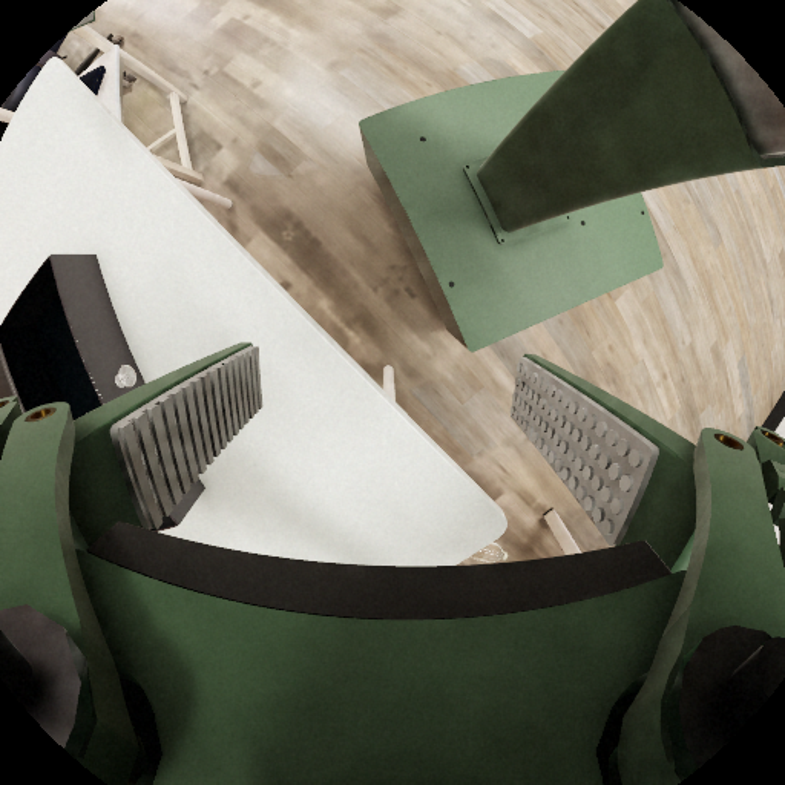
gripper advance to level with point (258, 307) - 11 cm.
end effector centering move for point (568, 85) - 17 cm to the right; 25 cm up.
gripper move toward point (247, 267) - 10 cm to the left; 5 cm up; 11 cm forward.
left/right shift for point (258, 307) - 9 cm to the left.
